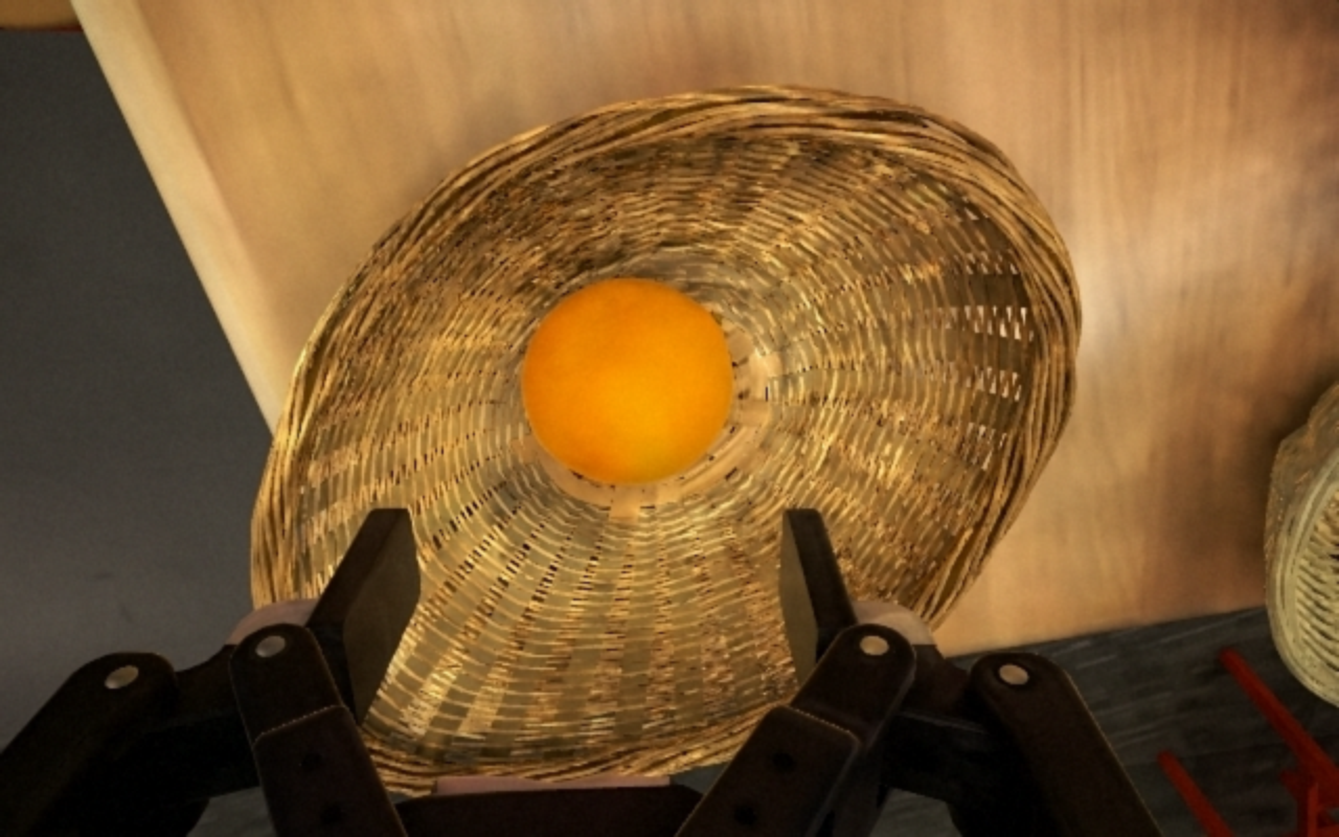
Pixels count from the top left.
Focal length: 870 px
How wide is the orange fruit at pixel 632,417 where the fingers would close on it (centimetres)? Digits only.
5.6

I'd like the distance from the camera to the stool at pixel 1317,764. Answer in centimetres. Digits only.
136.4

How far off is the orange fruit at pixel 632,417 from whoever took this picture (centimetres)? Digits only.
21.5

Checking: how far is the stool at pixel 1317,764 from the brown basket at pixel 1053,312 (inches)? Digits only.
63.1

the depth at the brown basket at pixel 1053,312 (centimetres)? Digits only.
18.5

